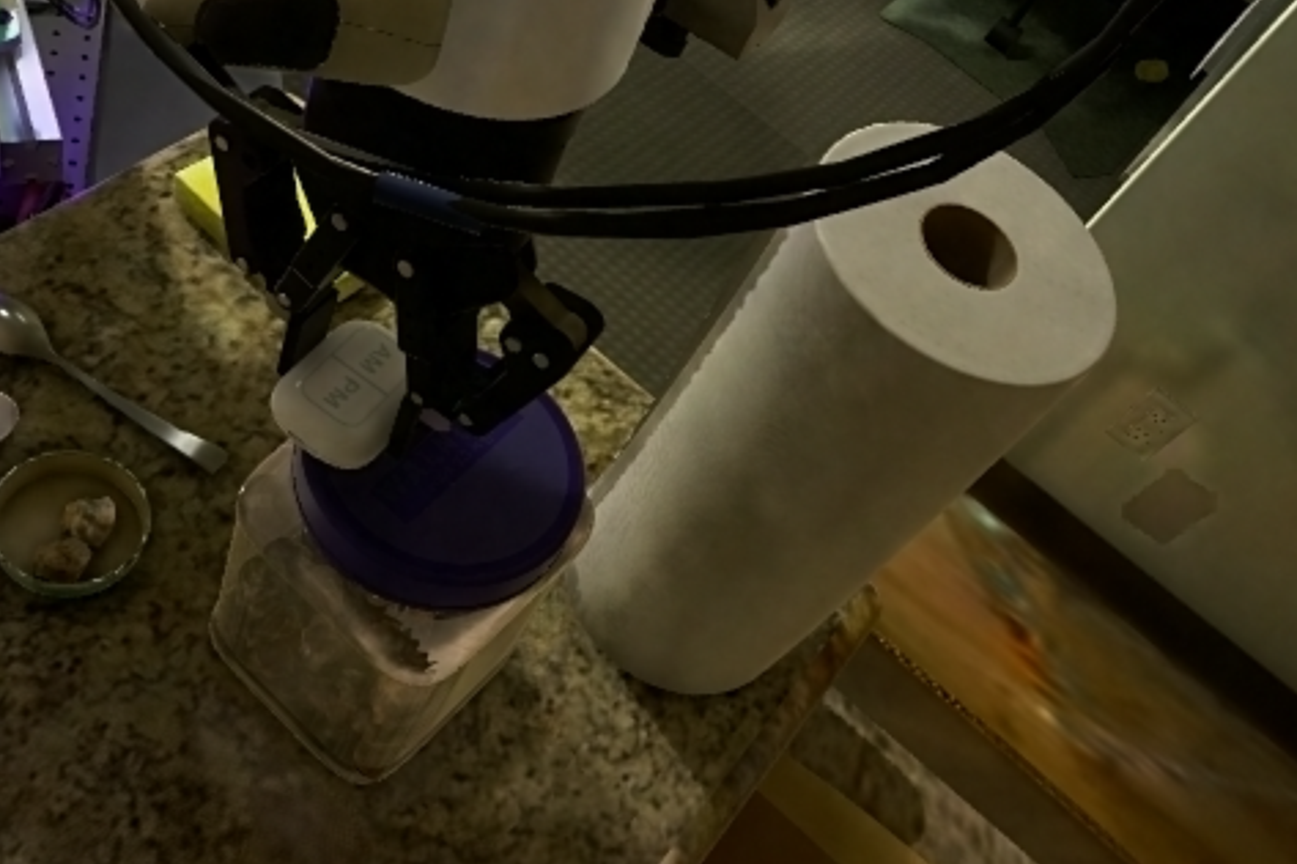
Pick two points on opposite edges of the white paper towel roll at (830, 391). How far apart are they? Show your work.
Actual size ≈ 30.2 cm
Edge pixels: (583, 625), (1047, 186)
Apparent size = √((1047 − 583)² + (625 − 186)²) = 639 px
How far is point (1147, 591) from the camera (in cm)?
202.9
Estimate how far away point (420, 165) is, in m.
0.334
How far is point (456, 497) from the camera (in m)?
0.492
